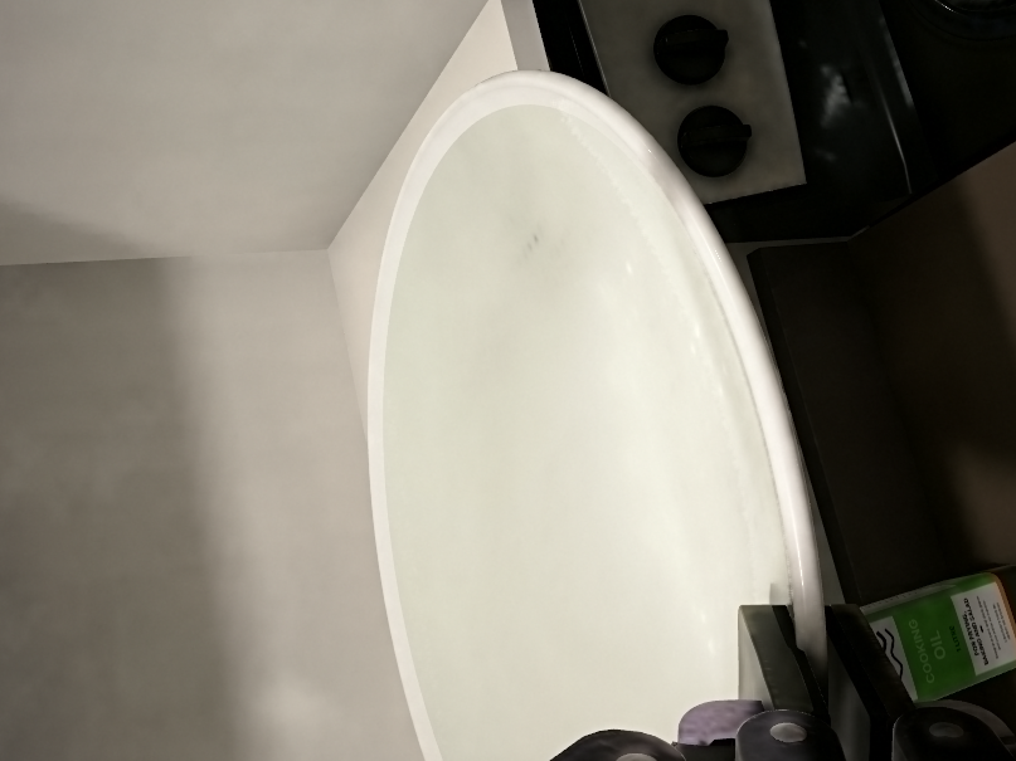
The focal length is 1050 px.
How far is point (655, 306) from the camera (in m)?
0.204
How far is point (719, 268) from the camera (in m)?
0.158
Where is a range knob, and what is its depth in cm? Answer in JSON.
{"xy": [688, 50], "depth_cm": 77.8}
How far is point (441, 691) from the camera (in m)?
0.298
